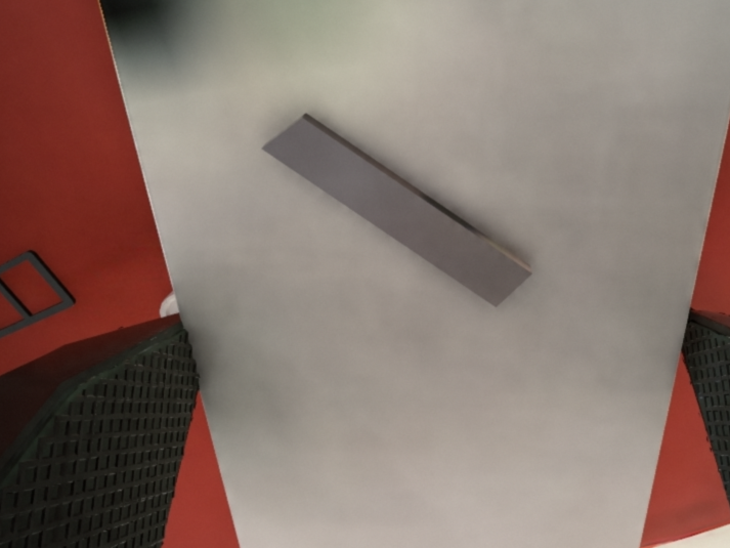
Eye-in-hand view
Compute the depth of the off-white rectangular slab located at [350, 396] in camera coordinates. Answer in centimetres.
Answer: 7.7 centimetres
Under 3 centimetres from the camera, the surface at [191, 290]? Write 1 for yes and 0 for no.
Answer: 0
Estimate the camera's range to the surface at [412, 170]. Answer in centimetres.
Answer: 6.0 centimetres
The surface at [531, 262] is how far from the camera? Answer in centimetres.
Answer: 6.4 centimetres
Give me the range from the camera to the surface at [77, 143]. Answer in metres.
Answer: 0.110 metres
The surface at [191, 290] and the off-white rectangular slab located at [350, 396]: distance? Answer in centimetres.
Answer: 2.4 centimetres
